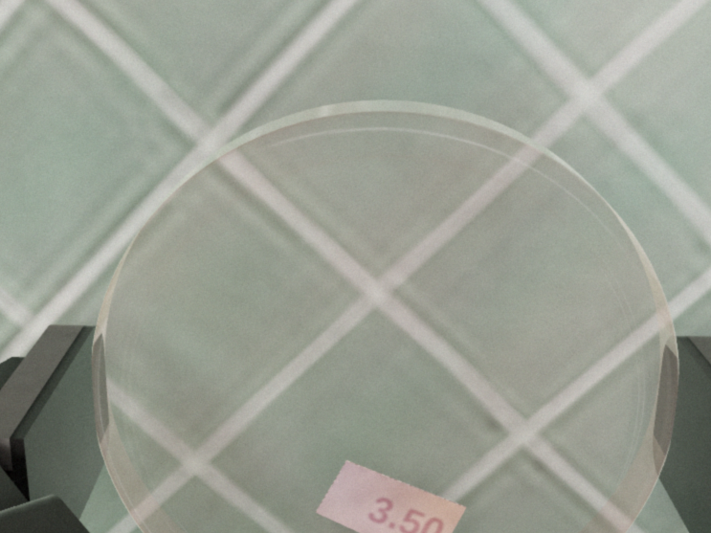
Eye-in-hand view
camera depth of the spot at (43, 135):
16.3 centimeters
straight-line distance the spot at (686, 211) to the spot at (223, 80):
8.0 centimeters
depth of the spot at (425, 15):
15.8 centimeters
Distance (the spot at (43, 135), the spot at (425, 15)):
6.6 centimeters
